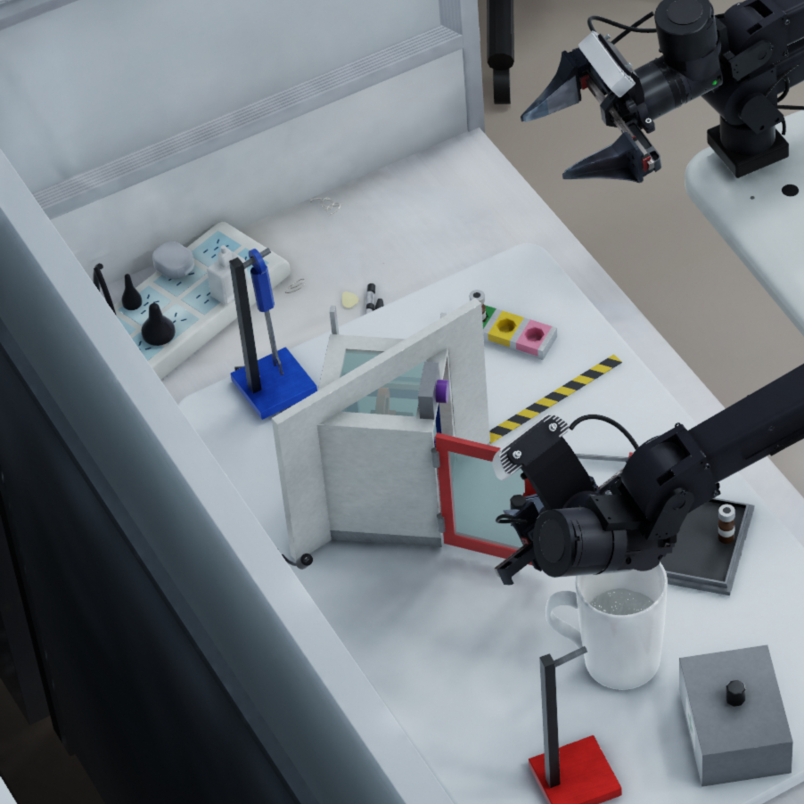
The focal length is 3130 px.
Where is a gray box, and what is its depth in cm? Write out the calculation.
Location: (740, 711)
Edge pixels: (720, 651), (750, 779)
Size in pixels = sqrt((750 - 720)**2 + (779 - 651)**2) = 131 px
Real size ~ 12.2 cm
Depth = focal length * real size / size in pixels = 3130 * 12.2 / 131 = 291.5 cm
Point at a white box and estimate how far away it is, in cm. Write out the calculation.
Location: (339, 446)
Edge pixels: (446, 312), (448, 544)
Size in pixels = sqrt((448 - 446)**2 + (544 - 312)**2) = 232 px
Real size ~ 23.2 cm
Depth = focal length * real size / size in pixels = 3130 * 23.2 / 232 = 313.0 cm
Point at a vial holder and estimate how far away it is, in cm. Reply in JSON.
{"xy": [512, 327], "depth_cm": 326.1}
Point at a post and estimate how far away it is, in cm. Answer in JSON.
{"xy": [588, 778], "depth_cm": 286.9}
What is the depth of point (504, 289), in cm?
330.4
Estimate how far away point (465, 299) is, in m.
3.29
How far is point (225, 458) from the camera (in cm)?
315.5
